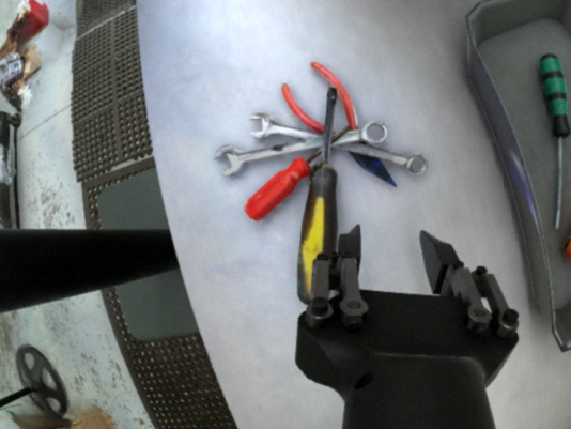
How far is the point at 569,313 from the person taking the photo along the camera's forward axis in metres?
0.22

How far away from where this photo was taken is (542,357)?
23.3cm

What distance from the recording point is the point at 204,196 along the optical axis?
28.9cm

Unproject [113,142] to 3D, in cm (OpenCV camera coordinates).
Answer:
(-81.6, -33.5, 128.0)

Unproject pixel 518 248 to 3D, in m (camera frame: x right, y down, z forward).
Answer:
(0.232, 0.036, 0.246)

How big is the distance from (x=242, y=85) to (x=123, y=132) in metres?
1.25

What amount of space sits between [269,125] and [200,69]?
4.34 inches

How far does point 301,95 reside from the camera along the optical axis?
28.0 cm

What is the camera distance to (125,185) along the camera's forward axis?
0.96 meters

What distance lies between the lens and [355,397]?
8.1 centimetres

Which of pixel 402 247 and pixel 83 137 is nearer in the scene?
pixel 402 247

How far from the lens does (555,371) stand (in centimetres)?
22.9

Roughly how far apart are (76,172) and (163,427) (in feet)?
4.47

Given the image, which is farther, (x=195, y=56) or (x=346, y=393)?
(x=195, y=56)

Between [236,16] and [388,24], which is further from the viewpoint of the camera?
[236,16]

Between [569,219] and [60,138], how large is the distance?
1954 mm

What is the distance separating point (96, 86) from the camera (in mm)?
1312
